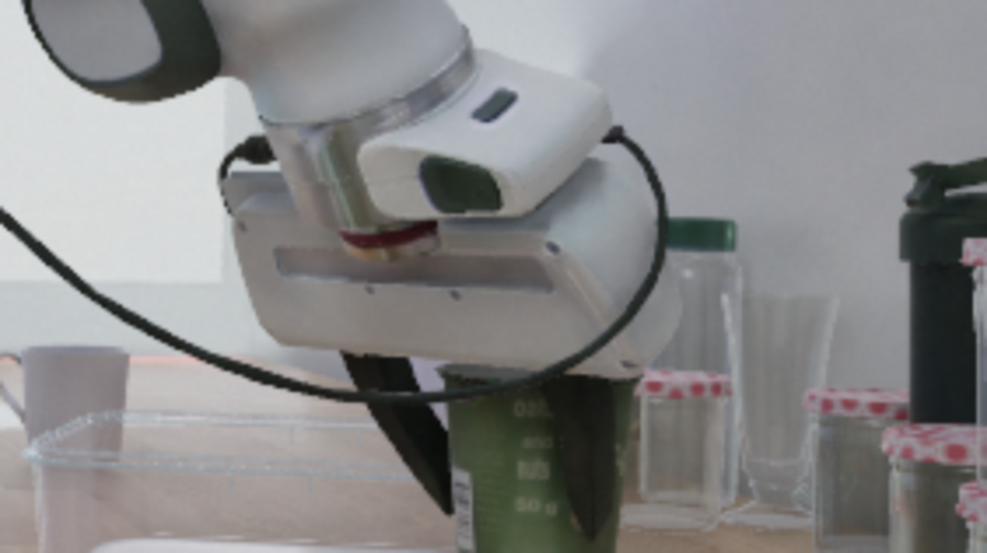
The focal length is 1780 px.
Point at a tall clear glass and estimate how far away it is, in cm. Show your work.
Position in the image: (778, 446)
Edges: (780, 294), (780, 532)
Span in pixels = 532 − 294 = 238 px
Actual span ≈ 14.9 cm
Distance from the camera = focal length × actual span / span in pixels = 1780 × 14.9 / 238 = 111.4 cm
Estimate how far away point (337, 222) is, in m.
0.686
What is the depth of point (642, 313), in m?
0.664
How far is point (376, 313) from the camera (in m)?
0.744
